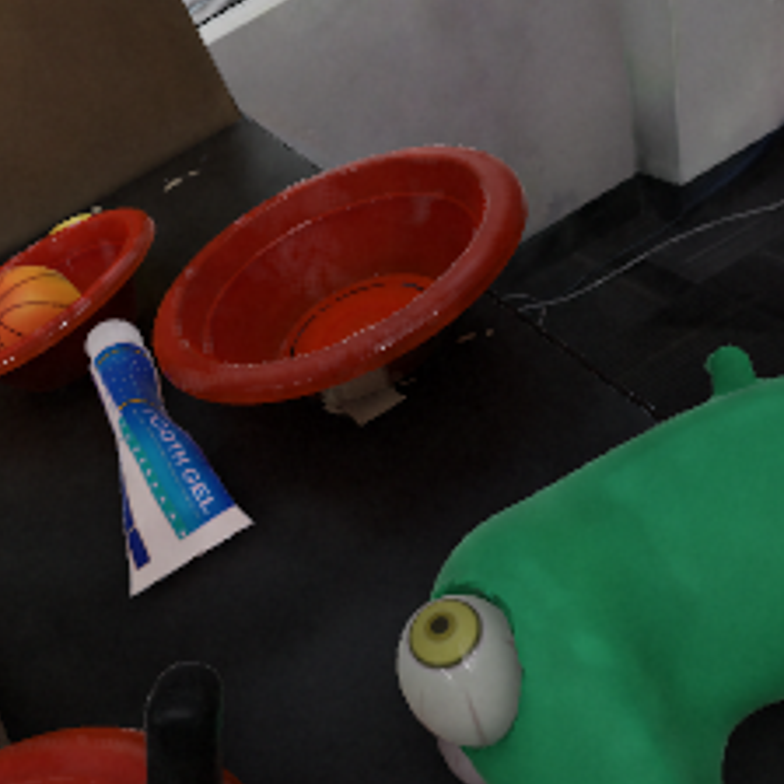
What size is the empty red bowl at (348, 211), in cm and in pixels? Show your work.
Physical size: about 16.0 cm
Opposite edges: (164, 373), (524, 193)
Size in pixels = sqrt((524 - 164)^2 + (373 - 193)^2) = 402 px
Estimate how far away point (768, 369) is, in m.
1.066
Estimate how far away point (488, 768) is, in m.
0.117
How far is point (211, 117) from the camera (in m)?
0.671
